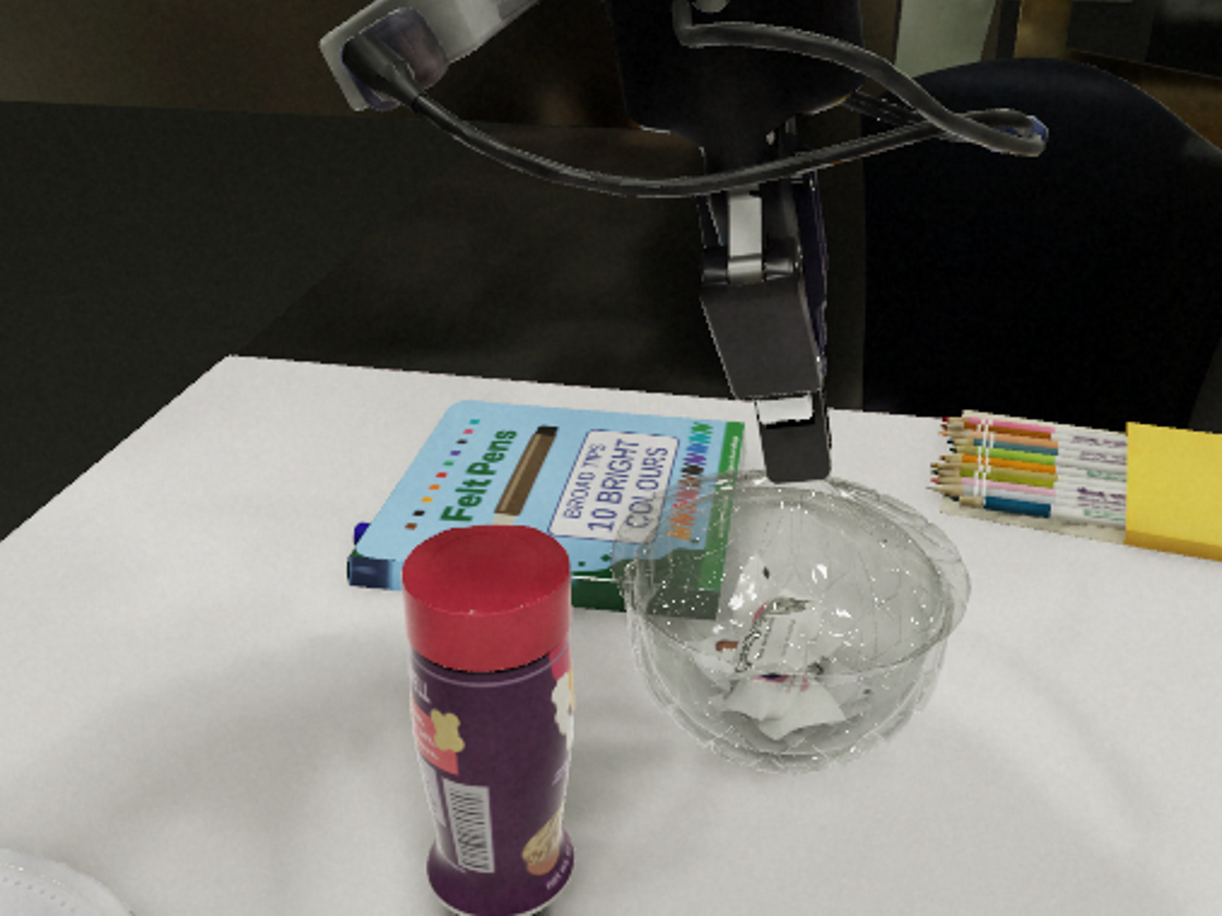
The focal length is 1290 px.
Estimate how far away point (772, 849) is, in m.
0.437
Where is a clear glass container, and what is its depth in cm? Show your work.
Pixel: (791, 606)
Endpoints: (610, 560), (970, 587)
Size in pixels = √((970 − 610)² + (587 − 560)²) = 361 px
Physical size ≈ 12.4 cm
Depth = focal length × physical size / size in pixels = 1290 × 12.4 / 361 = 44.3 cm
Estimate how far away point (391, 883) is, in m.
0.423
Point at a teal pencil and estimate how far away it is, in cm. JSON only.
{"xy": [1056, 514], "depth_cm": 62.8}
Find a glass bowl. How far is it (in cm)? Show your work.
Pixel: (736, 721)
Endpoints: (643, 682), (920, 711)
Size in pixels = √((920 − 643)² + (711 − 682)²) = 279 px
Physical size ≈ 9.9 cm
Depth = focal length × physical size / size in pixels = 1290 × 9.9 / 279 = 45.8 cm
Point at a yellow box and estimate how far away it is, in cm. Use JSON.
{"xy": [1208, 507], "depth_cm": 62.7}
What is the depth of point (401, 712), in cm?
50.2
